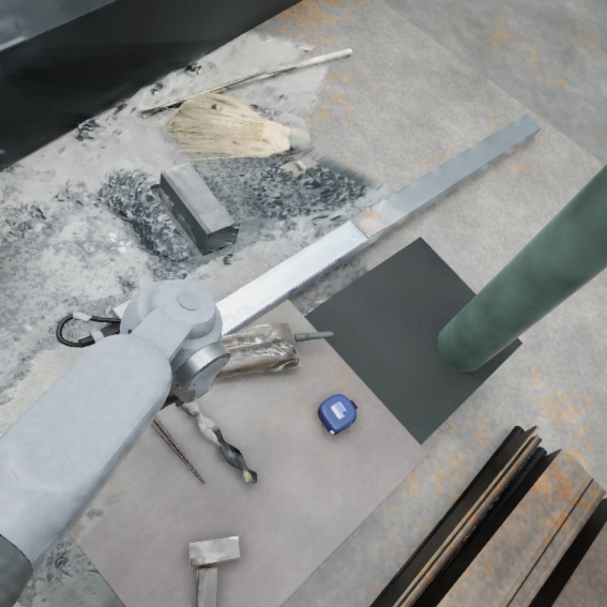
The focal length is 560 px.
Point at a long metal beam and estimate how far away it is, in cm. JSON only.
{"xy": [296, 273], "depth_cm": 132.2}
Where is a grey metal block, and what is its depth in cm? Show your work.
Position in the image: (186, 179)
Endpoints: (169, 169), (228, 247)
Size in pixels = √((228 - 169)² + (247 - 169)²) = 98 px
Actual size ≈ 21.9 cm
Distance from the camera = focal length · actual size / size in pixels = 560 · 21.9 / 98 = 125.1 cm
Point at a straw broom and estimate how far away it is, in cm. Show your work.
Position in the image: (263, 137)
Endpoints: (173, 117), (310, 141)
Size in pixels = √((310 - 173)² + (141 - 117)²) = 139 px
Actual size ≈ 36.4 cm
Distance from the camera = focal length · actual size / size in pixels = 560 · 36.4 / 139 = 146.6 cm
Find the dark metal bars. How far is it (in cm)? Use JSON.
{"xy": [521, 475], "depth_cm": 127.8}
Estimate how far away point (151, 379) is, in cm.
45.2
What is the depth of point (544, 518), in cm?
114.7
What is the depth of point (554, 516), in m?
1.156
